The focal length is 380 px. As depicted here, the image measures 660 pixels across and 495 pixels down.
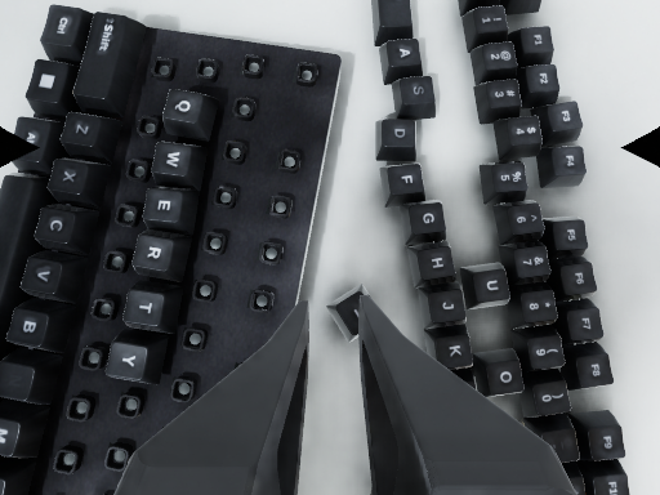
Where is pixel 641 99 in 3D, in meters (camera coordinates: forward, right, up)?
(0.184, 0.149, 0.071)

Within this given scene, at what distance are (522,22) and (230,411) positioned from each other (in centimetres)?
21.4

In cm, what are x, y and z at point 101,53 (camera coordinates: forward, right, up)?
(15.2, -9.1, 7.7)

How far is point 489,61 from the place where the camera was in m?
0.17

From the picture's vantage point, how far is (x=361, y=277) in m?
0.17

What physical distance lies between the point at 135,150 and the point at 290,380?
0.417 ft

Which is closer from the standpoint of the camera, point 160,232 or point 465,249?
point 160,232

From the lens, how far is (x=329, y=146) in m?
0.18

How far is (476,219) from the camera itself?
0.573ft

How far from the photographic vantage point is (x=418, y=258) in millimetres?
158

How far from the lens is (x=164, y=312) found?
0.14m

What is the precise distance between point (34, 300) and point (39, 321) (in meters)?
0.01

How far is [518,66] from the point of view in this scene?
0.573 ft

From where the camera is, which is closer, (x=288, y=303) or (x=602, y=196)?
(x=288, y=303)

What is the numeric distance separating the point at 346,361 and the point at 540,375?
0.264 ft

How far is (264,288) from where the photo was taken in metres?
0.15
